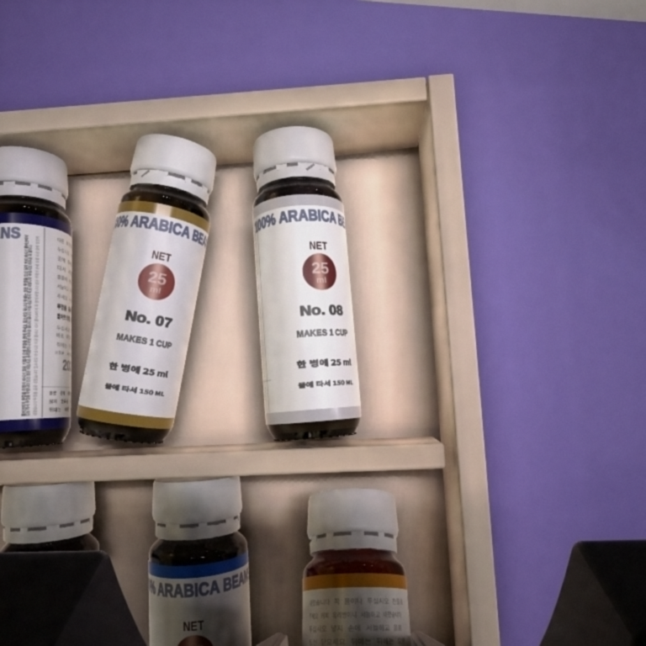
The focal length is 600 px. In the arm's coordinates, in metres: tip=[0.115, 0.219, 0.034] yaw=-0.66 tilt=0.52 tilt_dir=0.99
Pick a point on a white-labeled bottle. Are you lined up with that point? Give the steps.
White-labeled bottle: at (174, 243)
Where the gripper would land: (349, 633)
Offset right in the picture ≈ -0.039 m
Offset up in the picture ≈ 0.100 m
Picture right, in the arm's axes = (cos(yaw), sin(yaw)) = (cos(-0.66), sin(-0.66)) = (0.790, -0.613)
Picture up, in the arm's axes = (-sin(yaw), cos(yaw)) = (0.613, 0.790)
Move = offset right * picture right + offset up * picture up = -0.039 * (0.790, -0.613) + 0.100 * (0.613, 0.790) = (0.030, 0.103) m
New position = tip + move = (0.115, 0.219) + (0.030, 0.103) = (0.145, 0.322) m
Length of the move = sqrt(0.030^2 + 0.103^2) = 0.107 m
Lined up (within 0.02 m)? 0.107 >= 0.02, so no
